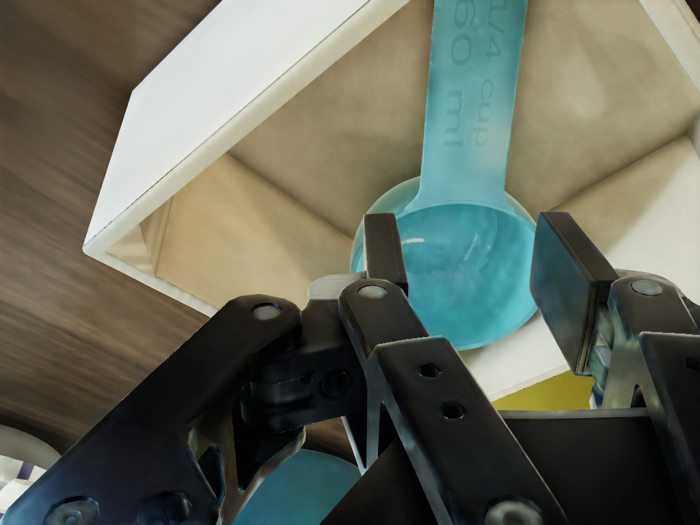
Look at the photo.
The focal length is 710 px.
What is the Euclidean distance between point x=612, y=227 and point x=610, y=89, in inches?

1.7 inches

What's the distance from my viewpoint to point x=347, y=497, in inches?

3.4 inches

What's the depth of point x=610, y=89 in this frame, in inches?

8.1 inches

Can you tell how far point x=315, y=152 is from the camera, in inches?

8.7 inches

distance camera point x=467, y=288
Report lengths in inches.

9.6 inches

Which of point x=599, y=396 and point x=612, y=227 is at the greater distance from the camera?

point x=612, y=227

